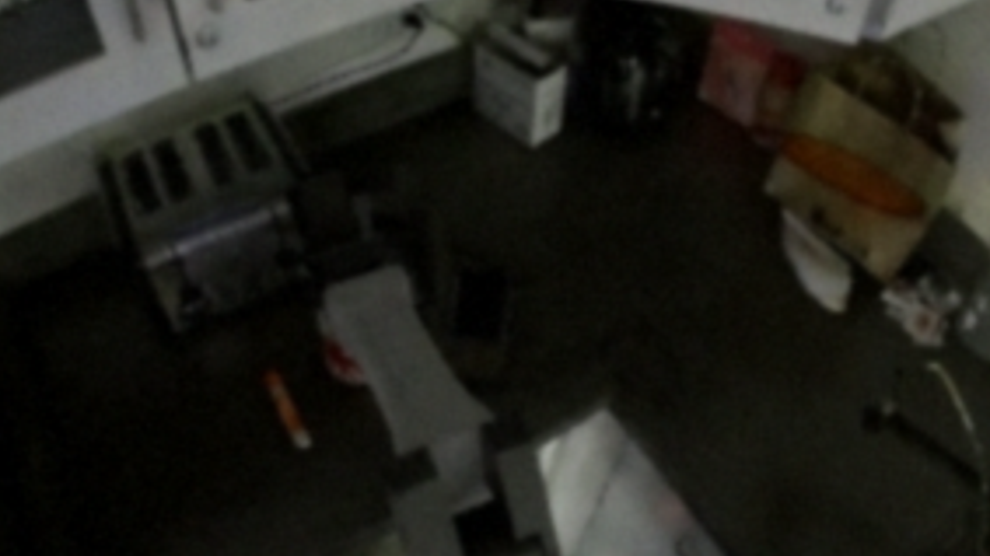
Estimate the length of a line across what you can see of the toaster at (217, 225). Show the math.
Real size ≈ 27.8 cm
Opposite edges: (178, 126), (249, 304)
Size in pixels = √((249 - 178)² + (304 - 126)²) = 192 px
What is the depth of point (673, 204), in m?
1.185
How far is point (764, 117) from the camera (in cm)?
122.0
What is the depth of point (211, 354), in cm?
106.6
